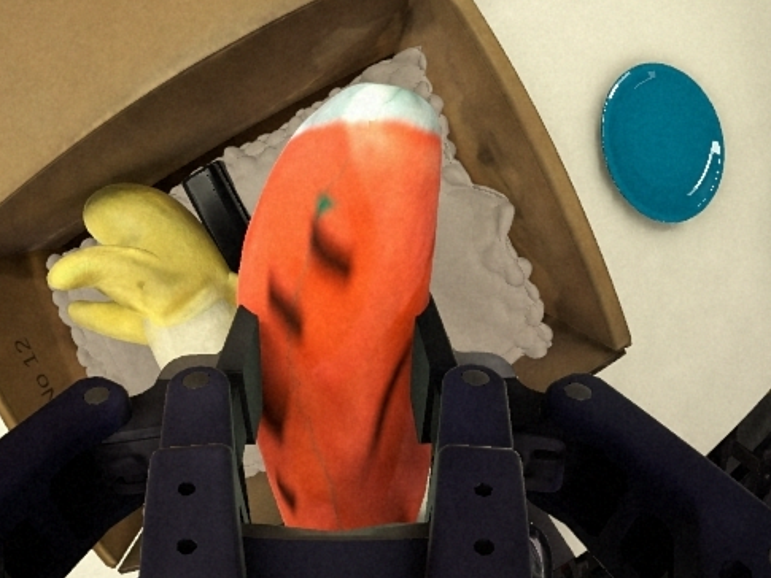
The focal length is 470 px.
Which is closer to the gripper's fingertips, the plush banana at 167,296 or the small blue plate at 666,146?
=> plush banana
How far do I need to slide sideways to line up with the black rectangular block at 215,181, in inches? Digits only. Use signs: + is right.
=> -2.2
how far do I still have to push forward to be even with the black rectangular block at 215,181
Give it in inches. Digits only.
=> 3.5
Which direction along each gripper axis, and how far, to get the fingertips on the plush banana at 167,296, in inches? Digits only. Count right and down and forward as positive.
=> [-2.7, 0.7, 2.0]
